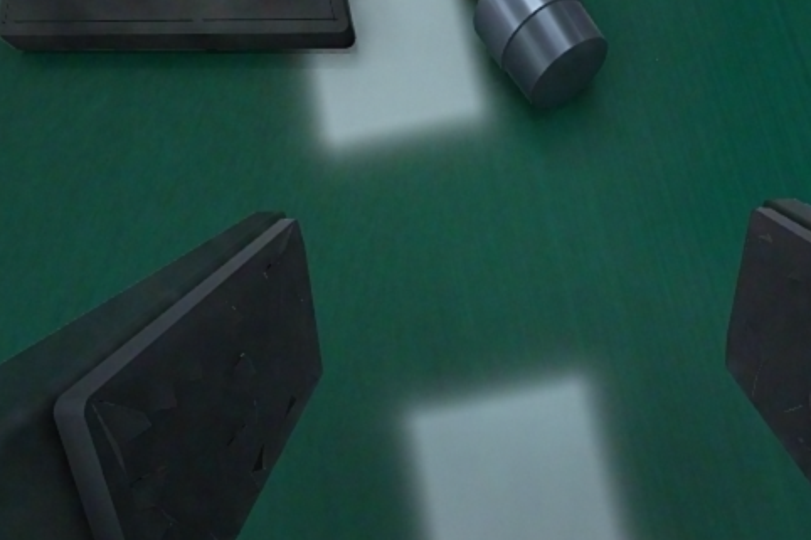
(1) aligned with the point at (625, 52) within 0.02 m? (Y/N)
Solution: N
(2) Looking through the wrist camera, do I go up or down to face the grey metal cylinder @ (517, 14) head-on?
Solution: up
(3) Current distance from fingertips to the point at (514, 301) in meters? Digits only.
Solution: 0.104
(4) How far forward must the end effector still travel before its fingertips draw level with the grey metal cylinder @ (517, 14) in meters? Digits only.
Solution: 0.116
